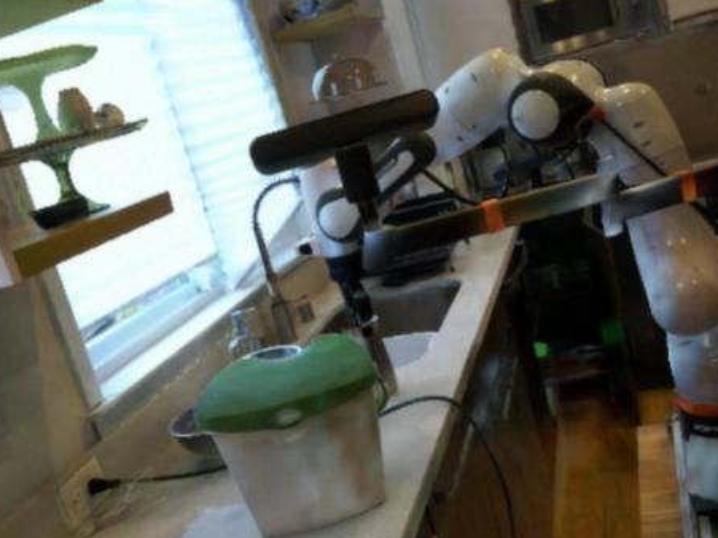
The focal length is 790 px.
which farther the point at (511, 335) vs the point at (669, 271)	The point at (511, 335).
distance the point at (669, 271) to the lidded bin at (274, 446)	59.9cm.
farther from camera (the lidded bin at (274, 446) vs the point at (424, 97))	The lidded bin at (274, 446).
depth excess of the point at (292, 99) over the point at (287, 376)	164.2cm.
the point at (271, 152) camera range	69.2cm.
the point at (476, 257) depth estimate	255.1cm.
